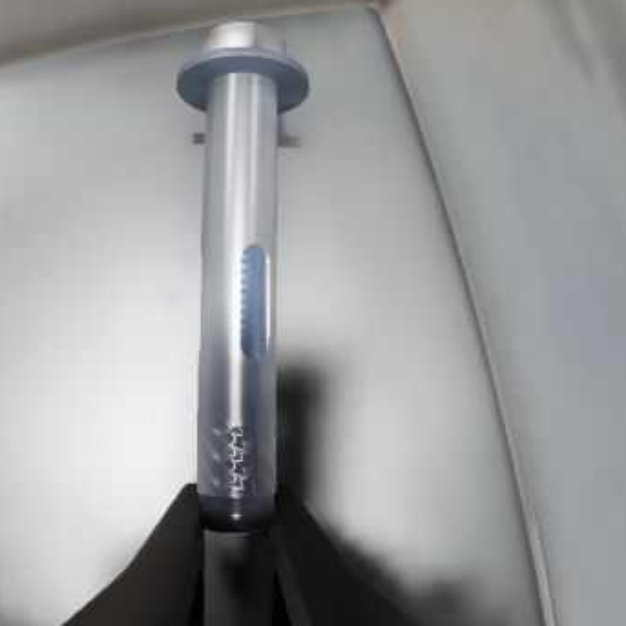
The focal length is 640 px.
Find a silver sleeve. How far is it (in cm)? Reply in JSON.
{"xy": [245, 130], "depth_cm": 10.2}
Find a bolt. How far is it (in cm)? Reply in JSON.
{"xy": [212, 513], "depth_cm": 9.3}
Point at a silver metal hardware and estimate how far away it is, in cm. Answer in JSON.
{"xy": [287, 75], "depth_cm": 10.5}
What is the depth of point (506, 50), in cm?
10.3
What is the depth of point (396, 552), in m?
0.122
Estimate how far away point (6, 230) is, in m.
0.128
